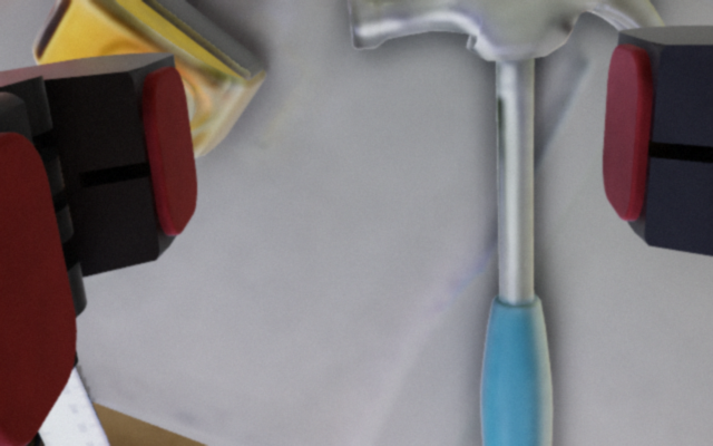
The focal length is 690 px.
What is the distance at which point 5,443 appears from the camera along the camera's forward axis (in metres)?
0.074

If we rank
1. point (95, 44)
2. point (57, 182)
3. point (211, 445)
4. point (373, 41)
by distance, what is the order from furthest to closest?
point (211, 445) > point (373, 41) > point (95, 44) > point (57, 182)

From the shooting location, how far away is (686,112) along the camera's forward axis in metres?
0.122

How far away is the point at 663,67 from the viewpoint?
0.122 metres

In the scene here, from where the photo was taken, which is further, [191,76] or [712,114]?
[191,76]

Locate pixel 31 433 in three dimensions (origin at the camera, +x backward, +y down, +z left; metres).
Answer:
(-0.080, 0.024, 0.038)

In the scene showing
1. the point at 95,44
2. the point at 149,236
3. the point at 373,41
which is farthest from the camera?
the point at 373,41

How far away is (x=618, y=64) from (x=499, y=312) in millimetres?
129

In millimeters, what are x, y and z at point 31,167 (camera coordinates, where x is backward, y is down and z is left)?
(-86, -7, 40)

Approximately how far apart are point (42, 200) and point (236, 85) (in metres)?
0.122

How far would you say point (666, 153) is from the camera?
13.0 centimetres

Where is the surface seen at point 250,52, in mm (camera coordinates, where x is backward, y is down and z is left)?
(-236, -58, 36)

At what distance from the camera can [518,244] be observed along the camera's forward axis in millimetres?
244

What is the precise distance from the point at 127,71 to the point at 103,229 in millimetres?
30

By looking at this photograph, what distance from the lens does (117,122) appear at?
12.9cm

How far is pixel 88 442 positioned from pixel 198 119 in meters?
0.171

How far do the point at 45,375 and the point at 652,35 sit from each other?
0.128 m

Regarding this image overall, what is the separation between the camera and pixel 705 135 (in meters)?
0.121

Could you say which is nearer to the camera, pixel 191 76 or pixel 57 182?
pixel 57 182

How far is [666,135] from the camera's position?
0.125m

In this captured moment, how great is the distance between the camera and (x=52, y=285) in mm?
90

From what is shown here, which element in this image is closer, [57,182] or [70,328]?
[70,328]

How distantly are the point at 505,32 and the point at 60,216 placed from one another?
0.151 metres
